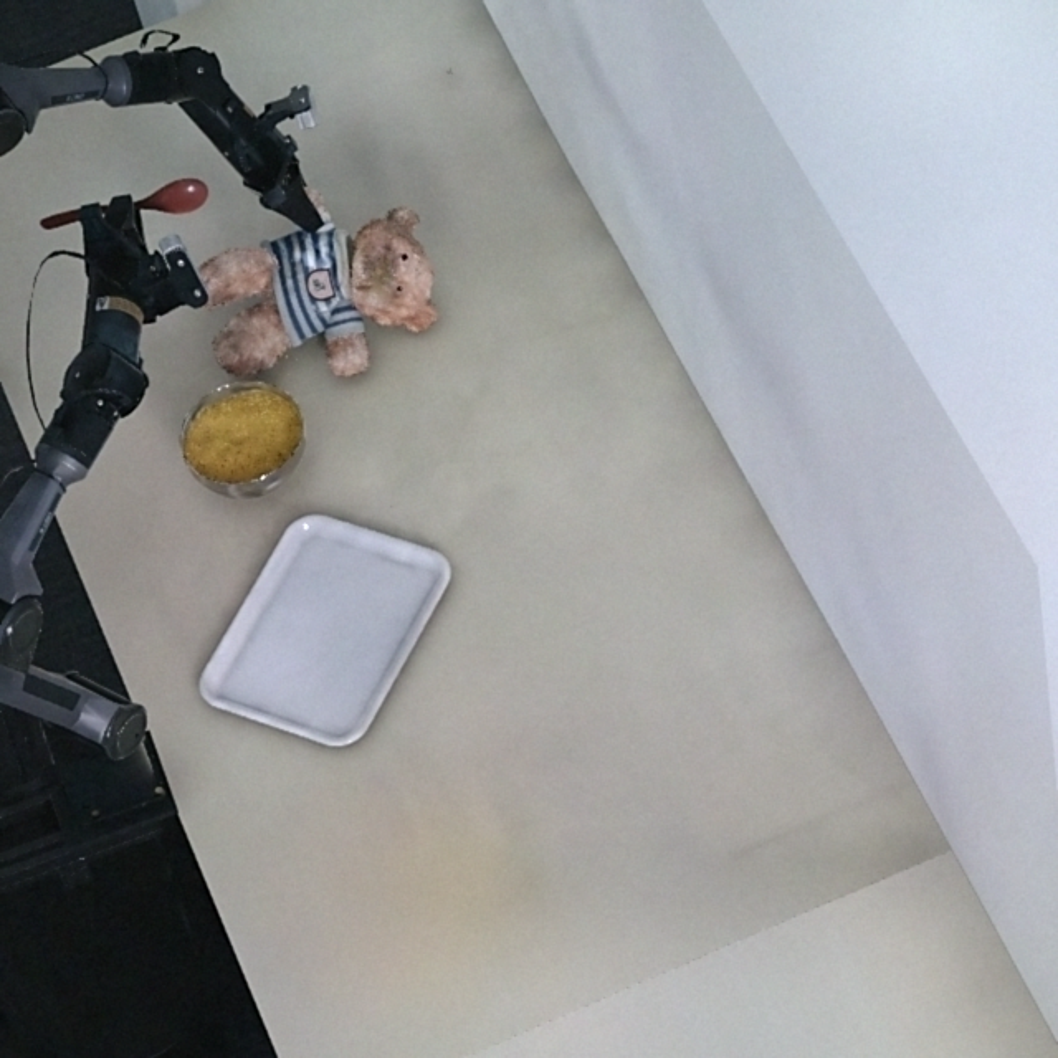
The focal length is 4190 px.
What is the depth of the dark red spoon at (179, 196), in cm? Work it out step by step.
Actual span ≈ 5.9 cm
Endpoints: (148, 196), (207, 196)
Apparent span = 207 - 148 = 59 px
Distance from the camera = focal length * actual span / apparent span = 4190 * 5.9 / 59 = 419.0 cm
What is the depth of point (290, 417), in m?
4.617
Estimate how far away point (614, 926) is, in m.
4.248
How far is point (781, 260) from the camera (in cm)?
385.9
